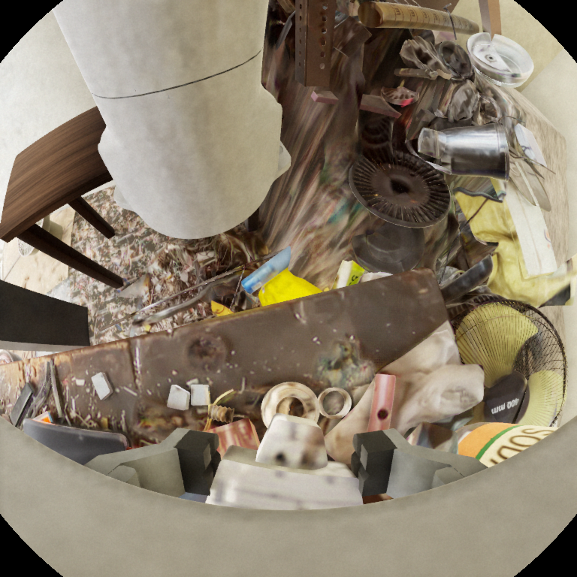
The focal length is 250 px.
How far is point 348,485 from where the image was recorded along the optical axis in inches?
2.44

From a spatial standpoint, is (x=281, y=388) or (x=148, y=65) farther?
(x=281, y=388)

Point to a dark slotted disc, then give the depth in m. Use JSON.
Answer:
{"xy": [402, 203], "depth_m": 0.399}

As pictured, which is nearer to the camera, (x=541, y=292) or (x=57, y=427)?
(x=57, y=427)

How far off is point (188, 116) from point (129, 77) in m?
0.040

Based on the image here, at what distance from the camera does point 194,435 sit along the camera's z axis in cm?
6.9

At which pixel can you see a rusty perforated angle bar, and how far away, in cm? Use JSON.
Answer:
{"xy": [305, 75], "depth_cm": 27.1}

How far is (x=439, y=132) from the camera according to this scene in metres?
0.374

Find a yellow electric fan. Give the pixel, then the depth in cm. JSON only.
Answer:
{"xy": [485, 326], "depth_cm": 39.3}

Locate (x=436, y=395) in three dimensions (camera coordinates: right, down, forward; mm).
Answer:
(147, 106, 204)

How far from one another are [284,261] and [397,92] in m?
0.448

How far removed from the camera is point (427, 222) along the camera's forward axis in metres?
0.363

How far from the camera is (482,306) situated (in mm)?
411

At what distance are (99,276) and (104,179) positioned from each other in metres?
0.406

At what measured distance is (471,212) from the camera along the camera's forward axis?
1.550 ft

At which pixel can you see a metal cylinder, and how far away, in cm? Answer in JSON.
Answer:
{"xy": [457, 146], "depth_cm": 35.7}

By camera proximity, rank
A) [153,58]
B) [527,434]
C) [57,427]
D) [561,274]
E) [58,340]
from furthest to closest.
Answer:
[58,340] → [561,274] → [57,427] → [527,434] → [153,58]

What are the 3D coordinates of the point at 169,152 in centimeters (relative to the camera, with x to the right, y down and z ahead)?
(-7.0, -7.9, 12.2)

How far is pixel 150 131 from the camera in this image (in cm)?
10.2

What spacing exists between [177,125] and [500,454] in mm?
317

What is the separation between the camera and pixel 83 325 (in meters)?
0.647
